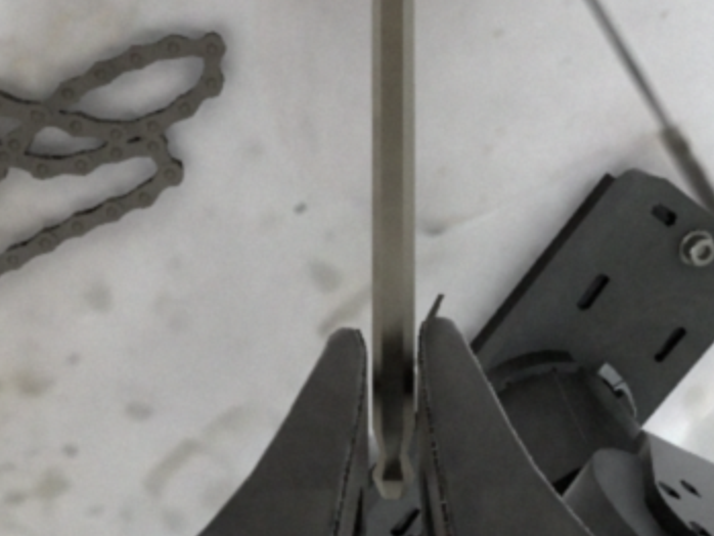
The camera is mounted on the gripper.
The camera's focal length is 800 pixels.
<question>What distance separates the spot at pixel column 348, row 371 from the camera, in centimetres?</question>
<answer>8.9 centimetres</answer>
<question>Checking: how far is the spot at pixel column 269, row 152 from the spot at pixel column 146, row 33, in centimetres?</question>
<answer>5.2 centimetres</answer>
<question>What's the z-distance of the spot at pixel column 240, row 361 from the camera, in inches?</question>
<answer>11.5 inches</answer>
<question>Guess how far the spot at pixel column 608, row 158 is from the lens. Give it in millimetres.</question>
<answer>281 millimetres</answer>
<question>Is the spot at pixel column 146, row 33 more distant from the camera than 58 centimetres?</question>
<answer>no</answer>
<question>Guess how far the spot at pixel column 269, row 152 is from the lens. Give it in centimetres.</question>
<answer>26.3 centimetres</answer>
